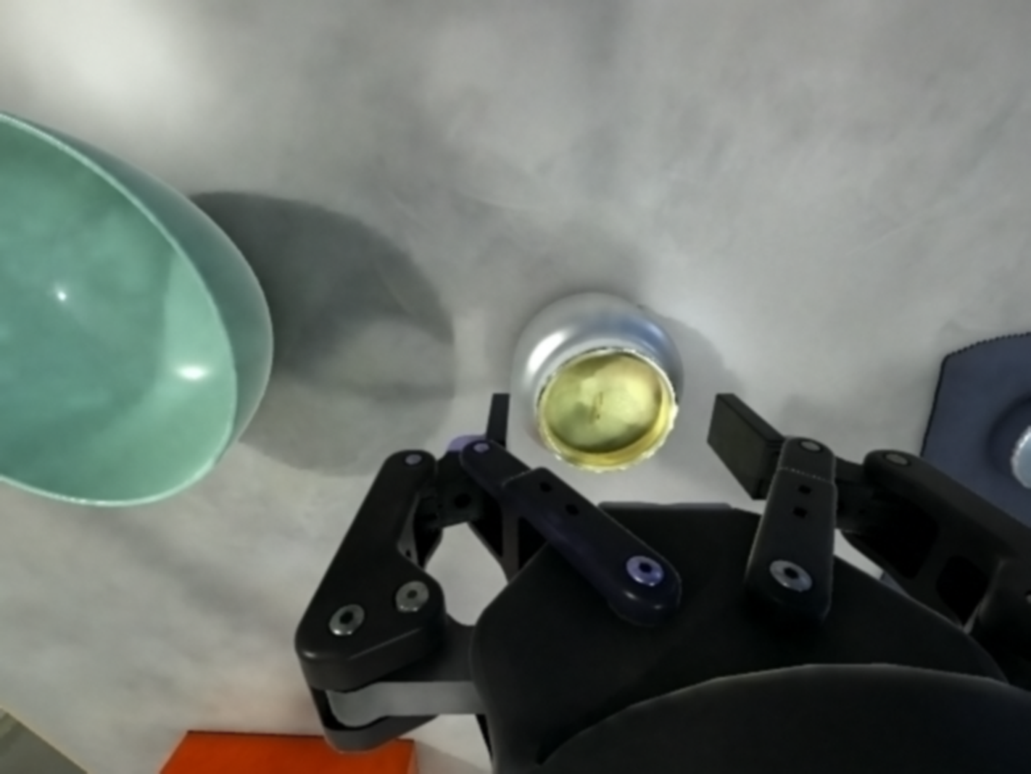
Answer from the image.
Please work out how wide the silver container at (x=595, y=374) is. approx. 7.5 cm
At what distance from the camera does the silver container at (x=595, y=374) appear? approx. 17.7 cm
